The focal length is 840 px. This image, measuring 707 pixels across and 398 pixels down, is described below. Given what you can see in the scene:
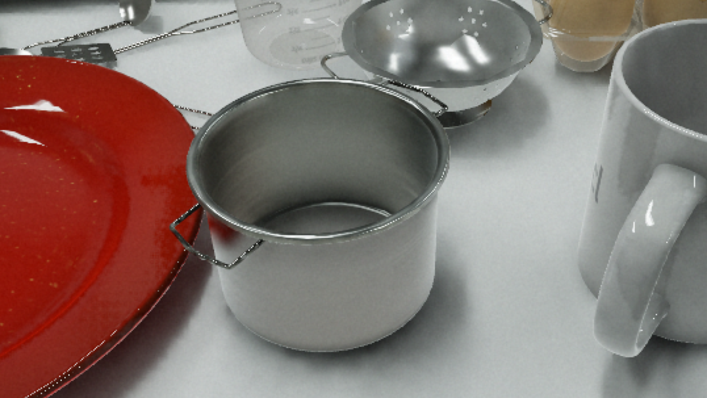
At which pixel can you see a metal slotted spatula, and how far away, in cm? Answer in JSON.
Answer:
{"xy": [107, 51], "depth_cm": 49.5}

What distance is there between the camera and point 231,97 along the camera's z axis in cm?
46.1

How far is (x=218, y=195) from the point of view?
1.129 feet

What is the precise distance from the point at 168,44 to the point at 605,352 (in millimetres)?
316

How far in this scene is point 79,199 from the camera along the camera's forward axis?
15.64 inches

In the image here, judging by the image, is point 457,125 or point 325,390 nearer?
point 325,390

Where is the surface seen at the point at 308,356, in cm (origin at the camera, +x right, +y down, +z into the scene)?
(-1.7, 6.1, 32.5)

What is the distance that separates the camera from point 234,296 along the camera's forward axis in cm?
32.6

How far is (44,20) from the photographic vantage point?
0.534m

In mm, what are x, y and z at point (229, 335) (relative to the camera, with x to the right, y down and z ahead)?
(-49, 54, 334)

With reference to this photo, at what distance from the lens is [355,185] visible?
0.382 m

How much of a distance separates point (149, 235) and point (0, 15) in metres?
0.269

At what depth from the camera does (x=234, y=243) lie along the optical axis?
0.300 m

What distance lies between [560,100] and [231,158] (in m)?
0.192

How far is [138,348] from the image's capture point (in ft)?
1.086

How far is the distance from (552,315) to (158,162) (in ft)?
0.620

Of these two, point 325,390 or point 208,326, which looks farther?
point 208,326

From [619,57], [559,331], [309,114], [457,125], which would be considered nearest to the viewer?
[619,57]

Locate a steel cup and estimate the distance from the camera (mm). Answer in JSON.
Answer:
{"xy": [296, 256], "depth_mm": 289}

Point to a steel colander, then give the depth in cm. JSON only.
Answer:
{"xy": [442, 55], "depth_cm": 46.5}
